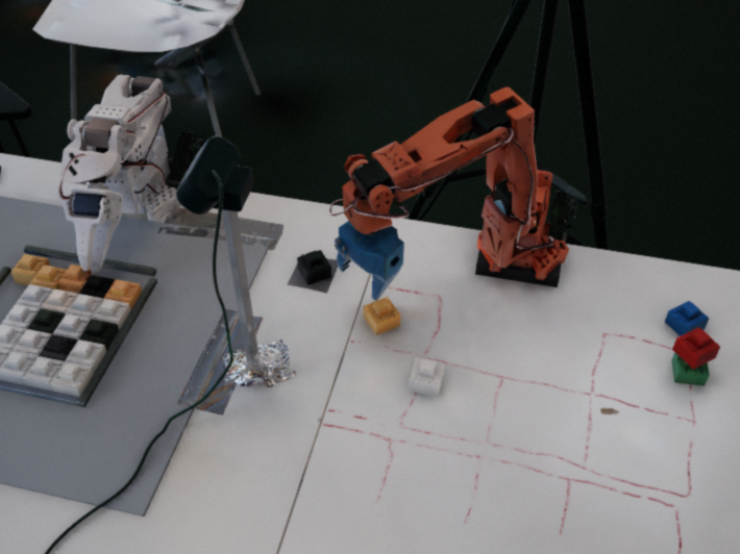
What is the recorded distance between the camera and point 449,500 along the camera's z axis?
33.20 inches

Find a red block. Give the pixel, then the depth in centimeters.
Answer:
[691,351], 91.2 centimeters

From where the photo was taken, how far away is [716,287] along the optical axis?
1.047 m

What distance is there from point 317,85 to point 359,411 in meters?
1.942

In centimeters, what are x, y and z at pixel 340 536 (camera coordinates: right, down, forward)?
(-2.8, 24.5, 81.6)

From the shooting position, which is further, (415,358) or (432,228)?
(432,228)

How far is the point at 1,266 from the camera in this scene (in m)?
1.068

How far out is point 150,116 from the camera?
1088 mm

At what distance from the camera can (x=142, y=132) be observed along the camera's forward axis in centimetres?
105.3

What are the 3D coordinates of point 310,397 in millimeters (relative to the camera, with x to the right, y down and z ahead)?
(-65, 130, 931)

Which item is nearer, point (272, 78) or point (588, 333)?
point (588, 333)

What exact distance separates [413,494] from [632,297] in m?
0.380

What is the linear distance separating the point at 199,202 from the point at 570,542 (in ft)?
1.521

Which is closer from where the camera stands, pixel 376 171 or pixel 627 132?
pixel 376 171

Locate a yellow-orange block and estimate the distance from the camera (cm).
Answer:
(388,313), 98.7 cm

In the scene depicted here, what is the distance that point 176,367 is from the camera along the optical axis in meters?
0.956

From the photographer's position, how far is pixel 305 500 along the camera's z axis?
0.842m

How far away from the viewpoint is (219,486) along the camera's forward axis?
855 millimetres

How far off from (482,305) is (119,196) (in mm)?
448

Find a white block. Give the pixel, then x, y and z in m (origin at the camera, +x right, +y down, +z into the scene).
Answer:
[427,378], at (0.062, 0.108, 0.922)
